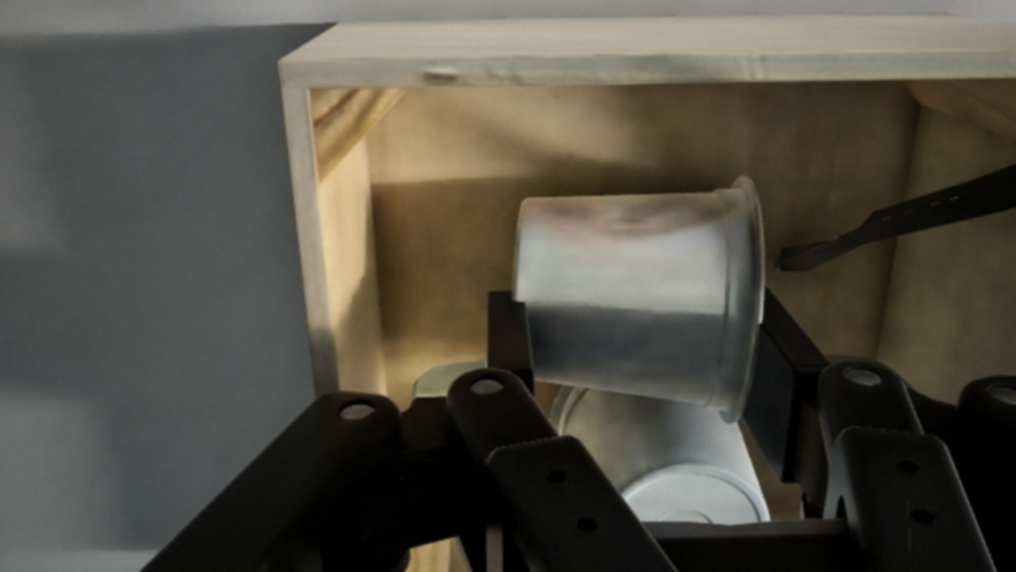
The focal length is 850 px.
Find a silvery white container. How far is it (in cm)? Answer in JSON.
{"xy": [621, 326], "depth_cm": 15.7}
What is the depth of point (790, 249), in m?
0.195
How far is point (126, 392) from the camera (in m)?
0.215
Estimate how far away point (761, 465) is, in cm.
22.4
